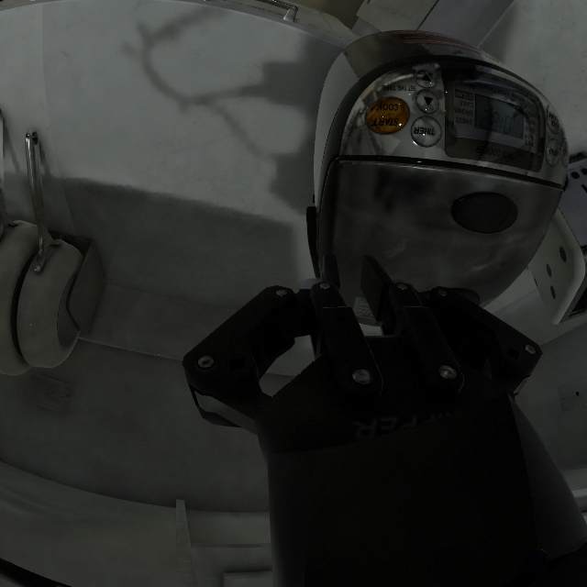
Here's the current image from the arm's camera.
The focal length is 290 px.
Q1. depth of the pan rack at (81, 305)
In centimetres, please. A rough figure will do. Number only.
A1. 49

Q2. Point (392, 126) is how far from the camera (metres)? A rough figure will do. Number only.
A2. 0.15

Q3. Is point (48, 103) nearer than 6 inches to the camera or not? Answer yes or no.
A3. no

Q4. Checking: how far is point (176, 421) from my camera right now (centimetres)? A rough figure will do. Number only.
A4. 59

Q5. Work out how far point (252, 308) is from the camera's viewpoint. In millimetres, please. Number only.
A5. 111

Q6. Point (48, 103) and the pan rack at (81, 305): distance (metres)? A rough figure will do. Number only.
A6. 0.40

